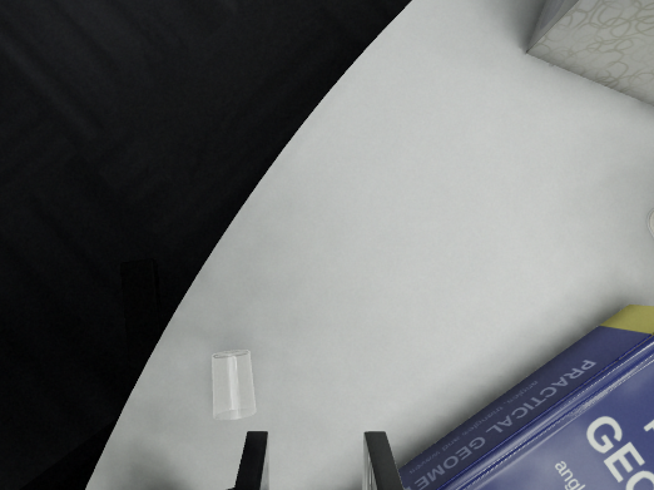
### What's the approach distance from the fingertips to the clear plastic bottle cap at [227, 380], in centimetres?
10.5 centimetres

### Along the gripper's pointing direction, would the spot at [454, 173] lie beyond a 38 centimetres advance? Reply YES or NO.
NO

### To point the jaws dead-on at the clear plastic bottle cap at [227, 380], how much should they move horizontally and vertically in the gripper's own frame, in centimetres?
4.6 centimetres left and 1.9 centimetres down

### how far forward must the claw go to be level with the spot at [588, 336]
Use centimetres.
13.1 centimetres

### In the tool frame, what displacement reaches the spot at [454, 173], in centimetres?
9.2 centimetres right, 9.6 centimetres up and 15.5 centimetres forward

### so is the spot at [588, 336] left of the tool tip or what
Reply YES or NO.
NO

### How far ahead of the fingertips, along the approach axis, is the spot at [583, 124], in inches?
6.4 inches

